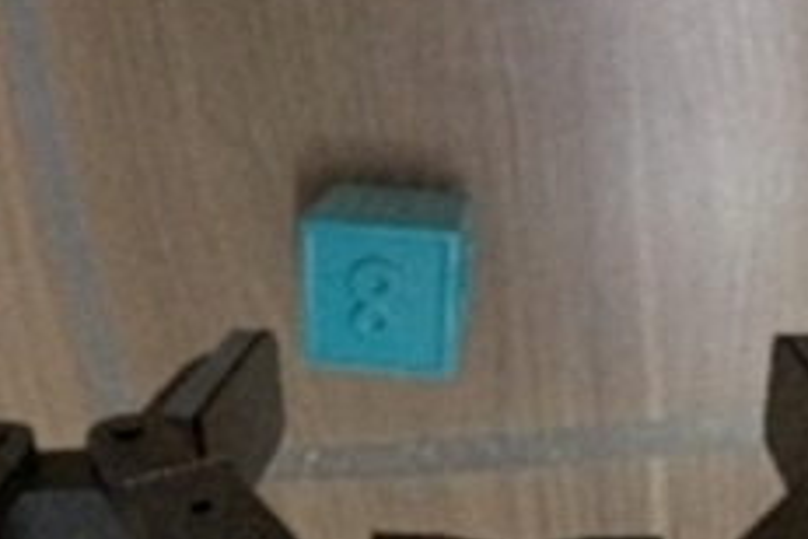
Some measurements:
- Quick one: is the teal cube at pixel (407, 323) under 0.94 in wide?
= No
